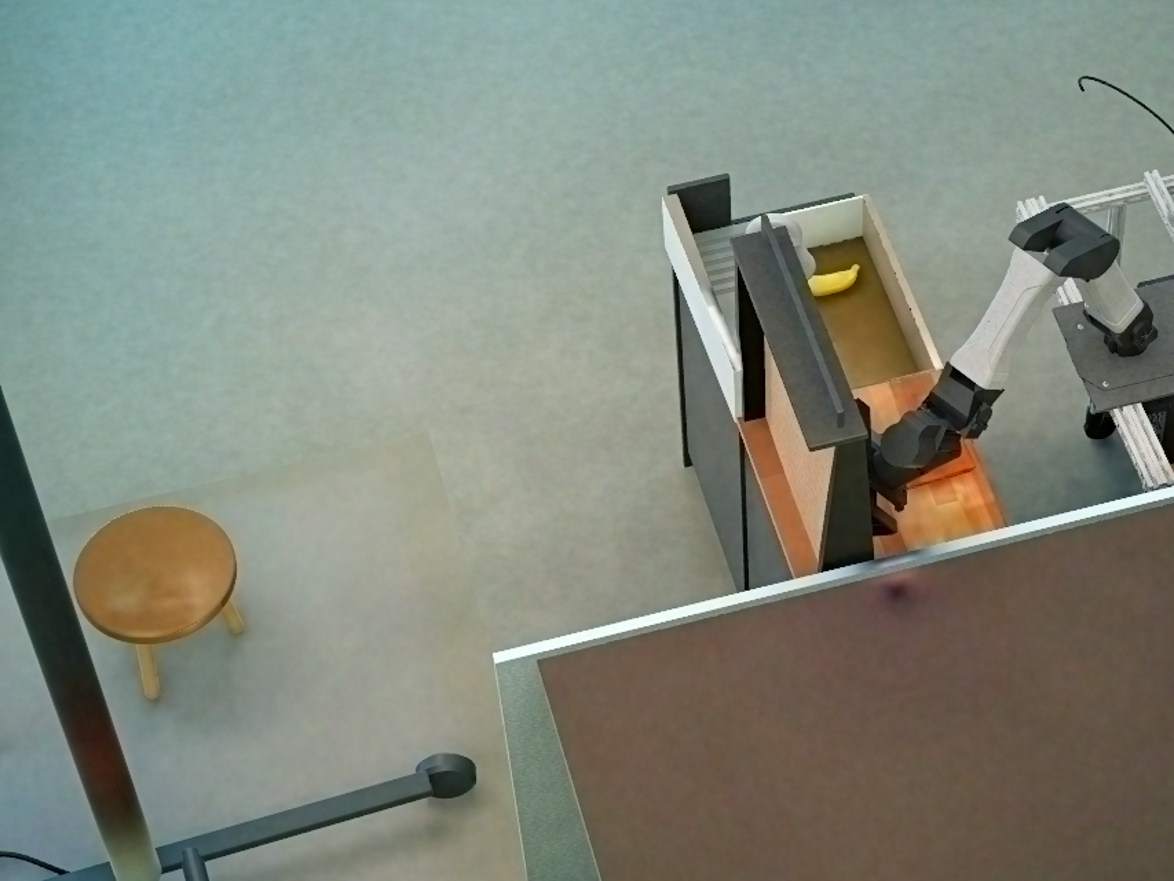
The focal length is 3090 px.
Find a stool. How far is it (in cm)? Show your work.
Location: (171, 556)
Opposite edges: (102, 633), (227, 535)
Size in pixels = √((227 − 102)² + (633 − 535)²) = 159 px
Physical size ≈ 23.9 cm
Distance from the camera = focal length × physical size / size in pixels = 3090 × 23.9 / 159 = 464.5 cm
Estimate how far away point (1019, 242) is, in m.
3.944
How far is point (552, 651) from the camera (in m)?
3.871
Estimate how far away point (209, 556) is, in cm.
462.8
